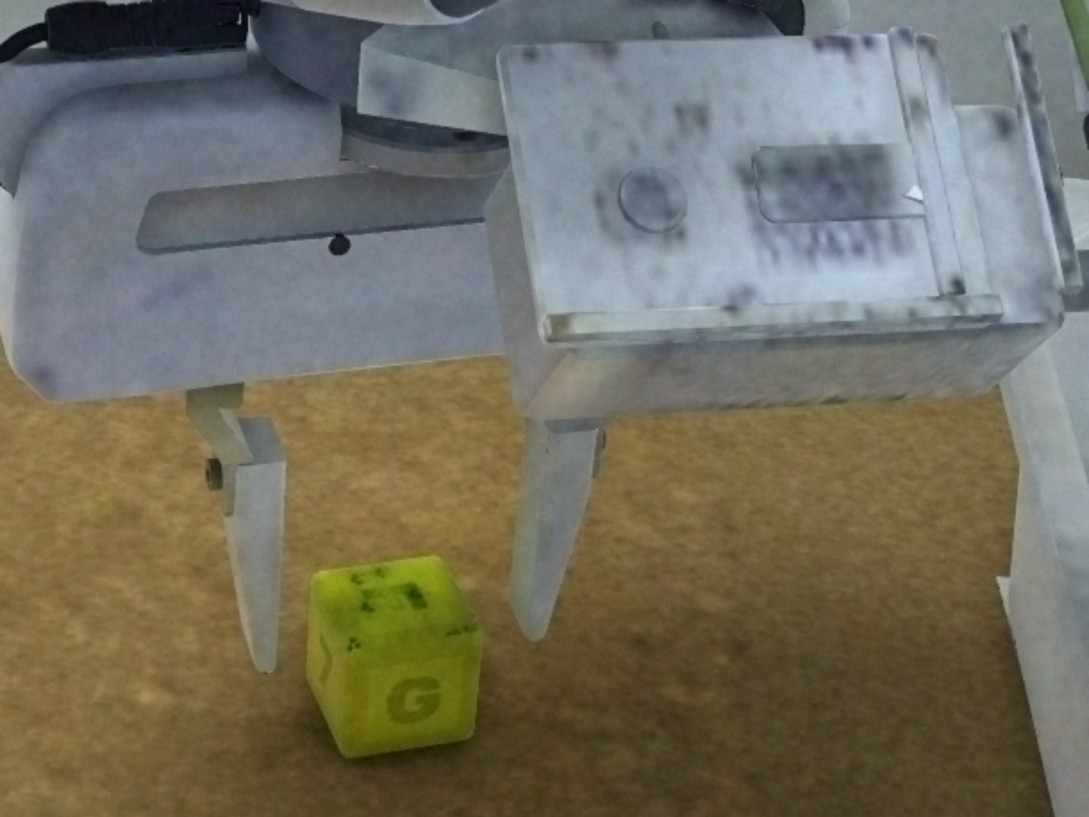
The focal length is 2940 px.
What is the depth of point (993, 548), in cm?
85.7
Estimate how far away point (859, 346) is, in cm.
57.0
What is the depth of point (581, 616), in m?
0.818
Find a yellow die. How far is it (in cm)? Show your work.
Location: (415, 651)
Opposite edges: (381, 563), (407, 748)
Apparent span = sqrt((407 - 381)^2 + (748 - 563)^2) = 187 px
True span: about 4.9 cm
Distance from the camera = focal length * true span / apparent span = 2940 * 4.9 / 187 = 77.0 cm
